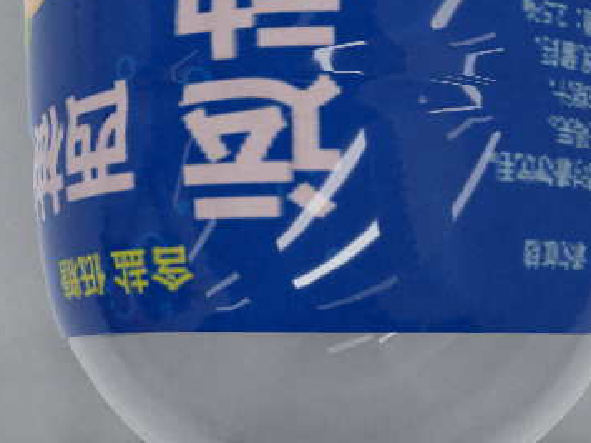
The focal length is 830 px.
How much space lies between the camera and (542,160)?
0.212 ft

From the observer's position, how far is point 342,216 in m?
0.06

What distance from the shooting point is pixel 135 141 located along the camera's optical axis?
0.215 ft

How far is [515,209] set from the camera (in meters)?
0.06

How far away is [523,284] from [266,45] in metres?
0.03

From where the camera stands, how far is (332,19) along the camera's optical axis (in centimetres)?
6.1

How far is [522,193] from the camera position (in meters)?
0.06

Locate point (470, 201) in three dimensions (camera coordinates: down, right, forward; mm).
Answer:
(-1, 13, 62)

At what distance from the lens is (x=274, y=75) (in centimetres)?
6.2

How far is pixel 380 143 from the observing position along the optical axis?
0.200 ft

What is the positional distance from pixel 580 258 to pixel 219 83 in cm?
3.2

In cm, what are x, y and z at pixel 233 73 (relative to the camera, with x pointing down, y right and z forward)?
(-1.1, -0.5, 6.3)

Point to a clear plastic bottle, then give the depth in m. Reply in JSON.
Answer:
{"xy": [293, 296], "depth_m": 0.061}

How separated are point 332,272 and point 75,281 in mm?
24

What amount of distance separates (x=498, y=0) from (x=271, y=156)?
0.068ft
